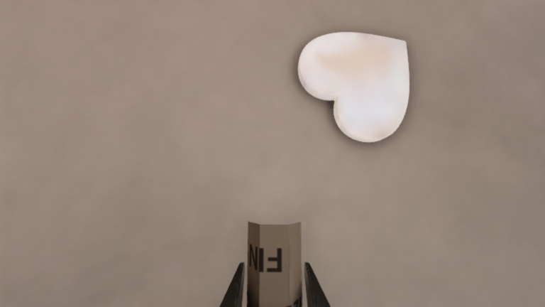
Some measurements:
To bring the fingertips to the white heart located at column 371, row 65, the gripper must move 7.2 cm to the right, 7.4 cm up and 11.2 cm forward.
